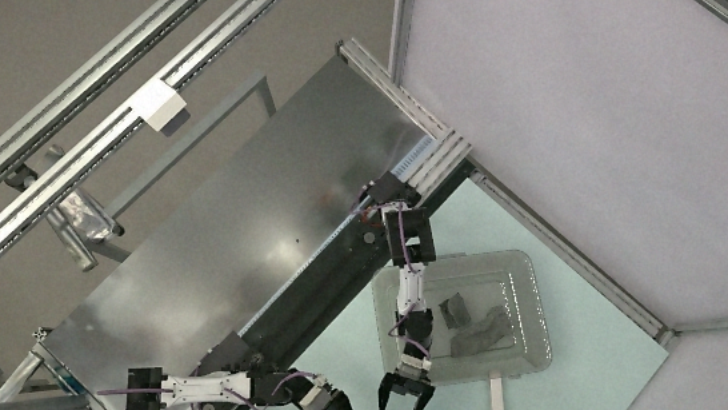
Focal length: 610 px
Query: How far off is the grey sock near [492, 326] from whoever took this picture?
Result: Close to 5.4 feet.
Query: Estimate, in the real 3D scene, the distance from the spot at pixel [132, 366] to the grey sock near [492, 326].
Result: It's about 3.1 feet.
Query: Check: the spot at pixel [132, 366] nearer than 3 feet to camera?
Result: no
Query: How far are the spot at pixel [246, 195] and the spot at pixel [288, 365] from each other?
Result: About 1.6 feet, straight-line.
